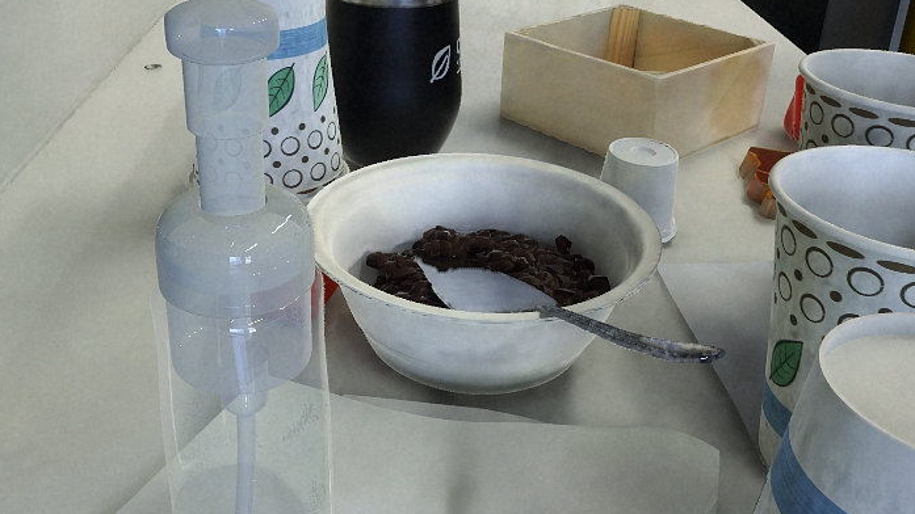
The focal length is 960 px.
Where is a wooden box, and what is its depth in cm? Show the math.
Position in the image: (704, 100)
Edges: (502, 58), (762, 110)
Span in pixels = sqrt((762 - 502)**2 + (110 - 58)**2) = 265 px
Real span ~ 18.6 cm
Distance from the camera = focal length * real span / span in pixels = 960 * 18.6 / 265 = 67.4 cm
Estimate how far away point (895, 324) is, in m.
0.230
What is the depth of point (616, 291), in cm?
37.2
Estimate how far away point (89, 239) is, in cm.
52.0
